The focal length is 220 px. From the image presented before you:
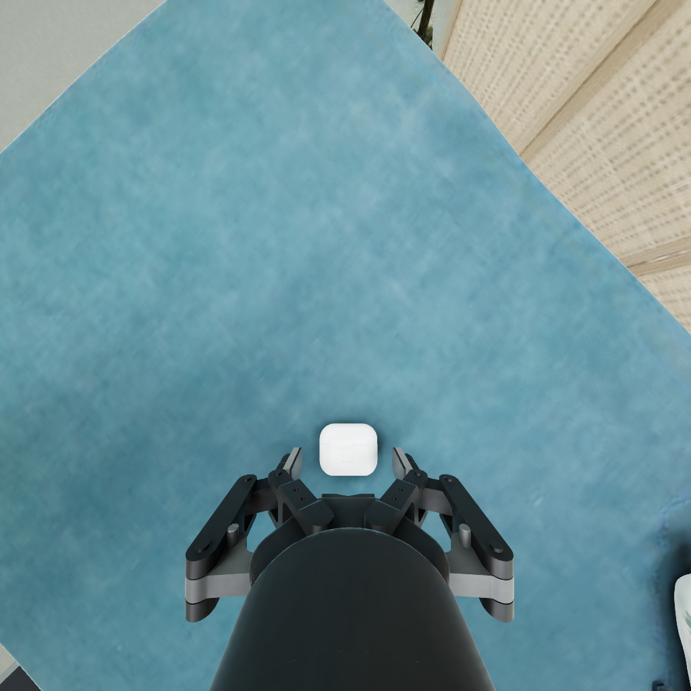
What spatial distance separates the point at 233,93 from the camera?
217 mm

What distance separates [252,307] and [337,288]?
3.42 inches

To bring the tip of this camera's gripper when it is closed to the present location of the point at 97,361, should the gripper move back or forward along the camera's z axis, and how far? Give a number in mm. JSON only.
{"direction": "forward", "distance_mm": 21}

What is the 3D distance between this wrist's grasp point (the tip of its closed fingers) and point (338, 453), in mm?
9

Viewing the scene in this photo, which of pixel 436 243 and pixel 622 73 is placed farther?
pixel 622 73

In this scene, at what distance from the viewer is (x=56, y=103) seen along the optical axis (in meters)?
0.22

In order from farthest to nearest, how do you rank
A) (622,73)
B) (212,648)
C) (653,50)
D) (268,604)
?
(622,73)
(653,50)
(212,648)
(268,604)

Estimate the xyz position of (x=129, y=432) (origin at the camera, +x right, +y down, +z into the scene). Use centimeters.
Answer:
(-21.4, 8.6, 21.4)

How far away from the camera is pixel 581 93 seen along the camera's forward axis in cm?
53.6

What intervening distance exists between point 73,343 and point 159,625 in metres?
0.29

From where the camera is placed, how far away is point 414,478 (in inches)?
5.52

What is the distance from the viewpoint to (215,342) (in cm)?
21.4

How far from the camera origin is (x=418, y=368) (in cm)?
21.3

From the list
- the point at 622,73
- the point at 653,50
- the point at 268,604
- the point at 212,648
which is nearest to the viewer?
the point at 268,604

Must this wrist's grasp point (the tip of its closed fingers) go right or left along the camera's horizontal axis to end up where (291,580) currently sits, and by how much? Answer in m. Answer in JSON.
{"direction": "left", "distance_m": 0.016}

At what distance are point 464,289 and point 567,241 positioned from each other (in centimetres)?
11.2

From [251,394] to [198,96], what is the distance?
0.30 m

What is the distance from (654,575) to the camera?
21.0 cm

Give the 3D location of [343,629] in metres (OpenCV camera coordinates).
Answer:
(0.000, 0.060, 0.046)

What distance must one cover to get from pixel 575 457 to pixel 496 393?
3.87 inches

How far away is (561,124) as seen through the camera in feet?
1.96

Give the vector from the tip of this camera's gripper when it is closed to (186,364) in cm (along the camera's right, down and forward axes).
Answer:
(-15.9, -8.1, 2.0)

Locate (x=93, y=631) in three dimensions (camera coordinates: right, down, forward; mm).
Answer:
(-247, 280, 212)

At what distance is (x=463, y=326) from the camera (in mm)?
213

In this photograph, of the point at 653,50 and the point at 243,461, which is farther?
the point at 653,50

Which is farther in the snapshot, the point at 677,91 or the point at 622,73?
the point at 622,73

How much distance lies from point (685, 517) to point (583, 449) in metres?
0.12
